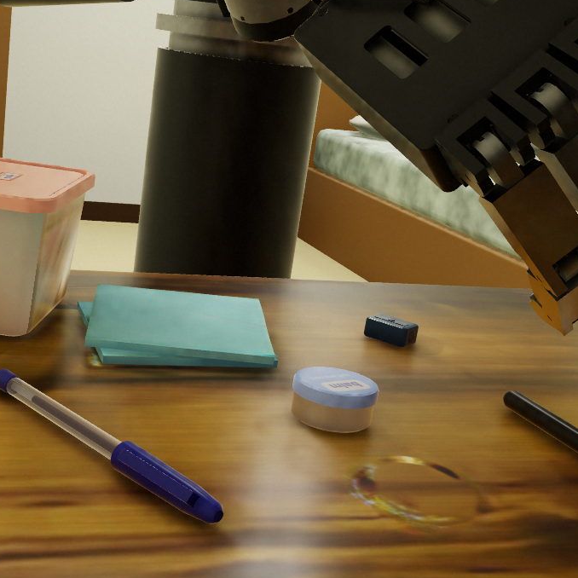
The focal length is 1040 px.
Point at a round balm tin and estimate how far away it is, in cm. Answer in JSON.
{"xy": [298, 408], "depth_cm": 45.9}
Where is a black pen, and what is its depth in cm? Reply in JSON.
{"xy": [555, 427], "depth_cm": 47.2}
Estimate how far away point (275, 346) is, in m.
0.564
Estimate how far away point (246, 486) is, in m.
0.391
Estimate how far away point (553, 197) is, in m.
0.434
